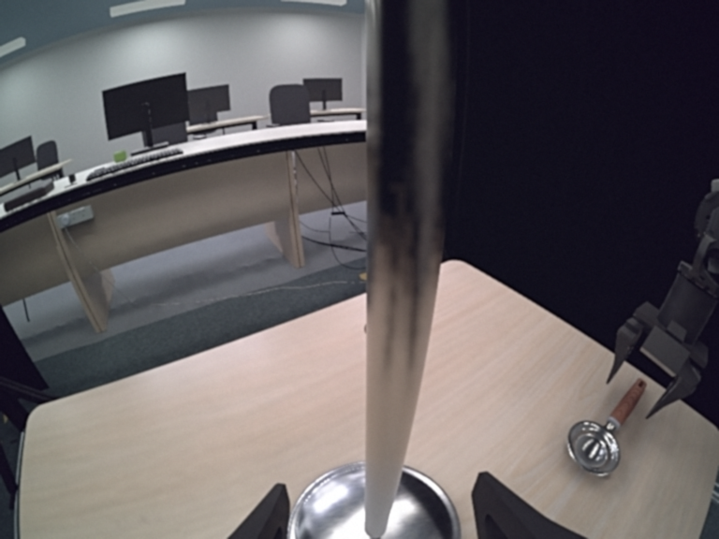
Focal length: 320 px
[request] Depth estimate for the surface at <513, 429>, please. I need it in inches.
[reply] 11.4 in
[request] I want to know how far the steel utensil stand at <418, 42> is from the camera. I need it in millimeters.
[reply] 44 mm
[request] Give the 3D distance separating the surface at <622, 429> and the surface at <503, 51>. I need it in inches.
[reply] 55.2 in
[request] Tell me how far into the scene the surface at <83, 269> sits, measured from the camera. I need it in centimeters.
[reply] 111.0 cm
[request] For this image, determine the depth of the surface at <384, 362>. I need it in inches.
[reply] 3.2 in
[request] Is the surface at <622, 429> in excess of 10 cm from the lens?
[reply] yes
